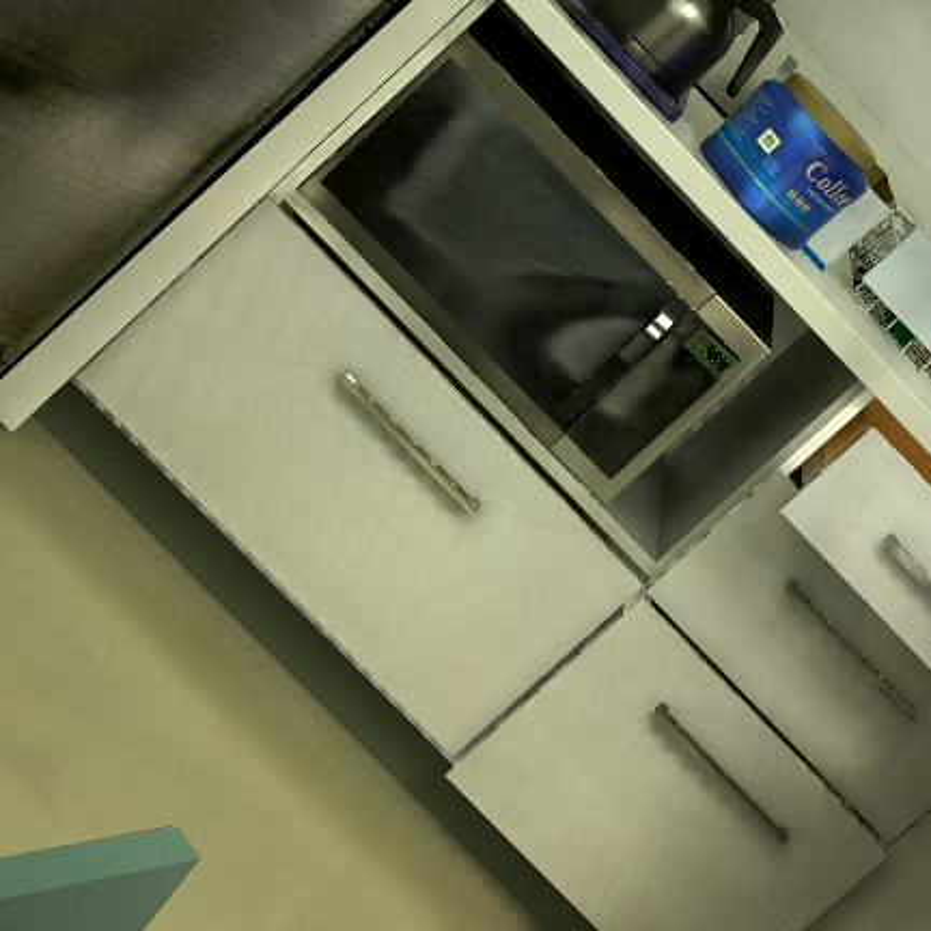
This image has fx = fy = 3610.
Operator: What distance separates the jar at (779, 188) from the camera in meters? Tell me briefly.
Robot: About 4.37 m.
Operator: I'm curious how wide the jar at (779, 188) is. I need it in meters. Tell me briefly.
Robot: Close to 0.18 m.
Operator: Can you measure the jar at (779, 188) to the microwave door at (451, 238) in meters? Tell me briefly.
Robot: That's roughly 0.41 m.
